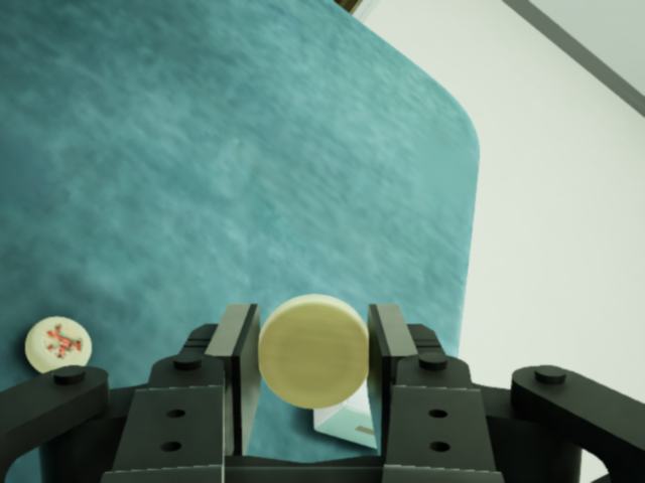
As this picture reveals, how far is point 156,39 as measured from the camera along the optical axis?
1.597 ft

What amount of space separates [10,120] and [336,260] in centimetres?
20.0

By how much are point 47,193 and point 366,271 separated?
19.9cm

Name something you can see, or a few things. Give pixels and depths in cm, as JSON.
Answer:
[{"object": "small cream disc", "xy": [56, 337], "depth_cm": 30.4}]

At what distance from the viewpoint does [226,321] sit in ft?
0.496

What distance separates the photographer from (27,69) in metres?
0.401

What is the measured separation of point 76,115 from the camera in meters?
0.402

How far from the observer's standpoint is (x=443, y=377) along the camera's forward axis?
0.119 m

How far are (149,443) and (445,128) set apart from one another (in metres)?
0.598

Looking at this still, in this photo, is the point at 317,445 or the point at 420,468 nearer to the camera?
the point at 420,468

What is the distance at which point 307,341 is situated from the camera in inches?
6.43

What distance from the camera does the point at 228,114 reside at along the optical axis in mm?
482

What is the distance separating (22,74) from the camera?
1.302 feet

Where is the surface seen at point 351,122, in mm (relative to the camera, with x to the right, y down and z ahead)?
(22, -93, 567)

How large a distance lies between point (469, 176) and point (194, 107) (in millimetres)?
263

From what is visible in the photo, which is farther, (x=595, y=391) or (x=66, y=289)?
(x=66, y=289)

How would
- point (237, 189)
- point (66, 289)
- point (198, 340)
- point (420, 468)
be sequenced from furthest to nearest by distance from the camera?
point (237, 189) → point (66, 289) → point (198, 340) → point (420, 468)

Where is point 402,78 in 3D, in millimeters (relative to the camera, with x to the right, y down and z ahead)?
(73, -148, 666)
